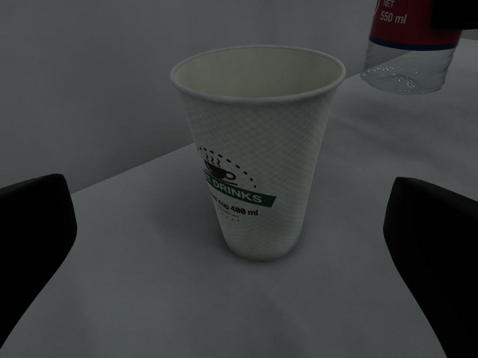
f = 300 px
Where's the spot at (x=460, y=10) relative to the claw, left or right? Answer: right
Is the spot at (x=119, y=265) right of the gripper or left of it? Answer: left
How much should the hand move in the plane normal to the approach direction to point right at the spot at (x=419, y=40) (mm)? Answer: right: 122 millimeters; up: 46 millimeters
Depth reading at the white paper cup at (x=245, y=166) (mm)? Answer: 147 millimeters
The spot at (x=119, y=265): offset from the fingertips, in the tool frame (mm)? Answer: left: 82 millimeters; down: 94 millimeters; forward: 78 millimeters
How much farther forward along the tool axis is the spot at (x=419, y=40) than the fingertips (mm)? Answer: 141 millimeters
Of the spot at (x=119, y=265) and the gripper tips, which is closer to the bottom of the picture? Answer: the spot at (x=119, y=265)
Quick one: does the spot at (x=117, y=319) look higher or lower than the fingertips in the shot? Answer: lower
